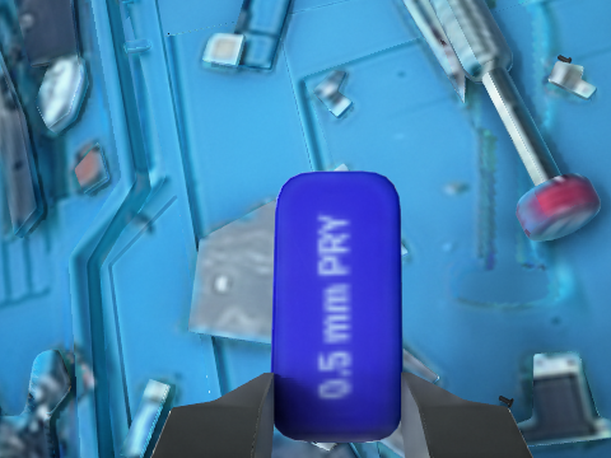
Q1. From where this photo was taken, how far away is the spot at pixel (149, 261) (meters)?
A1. about 0.26 m

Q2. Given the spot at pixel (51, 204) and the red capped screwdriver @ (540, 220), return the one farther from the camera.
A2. the spot at pixel (51, 204)

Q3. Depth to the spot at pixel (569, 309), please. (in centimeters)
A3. about 22 cm

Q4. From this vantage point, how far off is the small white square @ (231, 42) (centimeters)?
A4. about 26 cm

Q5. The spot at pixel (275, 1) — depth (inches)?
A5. about 10 in

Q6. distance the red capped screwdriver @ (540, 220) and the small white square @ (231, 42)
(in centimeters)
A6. about 10 cm

